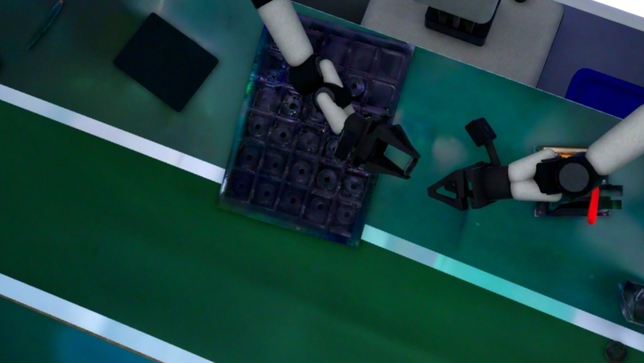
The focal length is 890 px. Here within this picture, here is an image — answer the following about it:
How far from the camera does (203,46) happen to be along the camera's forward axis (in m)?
1.84

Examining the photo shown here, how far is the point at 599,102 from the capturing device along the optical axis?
6.523 feet

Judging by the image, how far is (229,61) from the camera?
6.010 ft

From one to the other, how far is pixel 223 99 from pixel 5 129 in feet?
1.52

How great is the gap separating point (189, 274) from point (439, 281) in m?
0.50

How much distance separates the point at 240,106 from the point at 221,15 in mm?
195

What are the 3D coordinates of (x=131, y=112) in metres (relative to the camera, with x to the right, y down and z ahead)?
(-0.393, -0.142, 1.839)

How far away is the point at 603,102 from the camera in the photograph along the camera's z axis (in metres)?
1.99

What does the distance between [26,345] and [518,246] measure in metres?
1.00

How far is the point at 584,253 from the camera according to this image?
1.72 metres

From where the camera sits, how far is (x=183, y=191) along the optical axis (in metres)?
1.81

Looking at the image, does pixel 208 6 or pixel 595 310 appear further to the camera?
pixel 208 6

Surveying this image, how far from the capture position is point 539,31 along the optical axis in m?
2.23

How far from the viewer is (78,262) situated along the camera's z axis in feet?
5.95

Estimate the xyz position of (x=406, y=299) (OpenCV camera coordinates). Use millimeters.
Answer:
(165, 229, 1740)

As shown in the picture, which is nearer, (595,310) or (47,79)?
(595,310)
